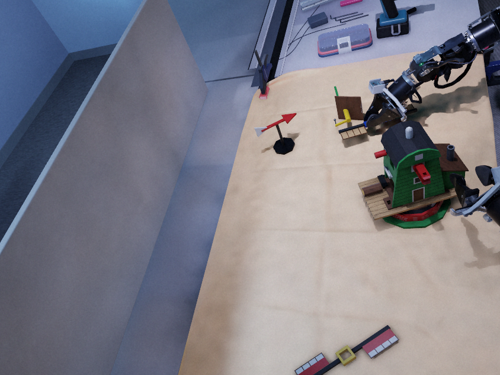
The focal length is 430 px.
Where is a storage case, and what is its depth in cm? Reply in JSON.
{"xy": [335, 42], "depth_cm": 152.6}
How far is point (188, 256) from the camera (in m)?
1.209
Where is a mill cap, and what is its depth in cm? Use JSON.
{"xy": [407, 143], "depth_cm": 89.6}
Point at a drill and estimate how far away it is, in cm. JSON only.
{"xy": [398, 22], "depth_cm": 145.0}
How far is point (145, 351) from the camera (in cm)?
107.1
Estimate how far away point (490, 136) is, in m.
1.107
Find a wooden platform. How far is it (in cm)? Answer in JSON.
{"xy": [369, 187], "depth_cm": 104.7}
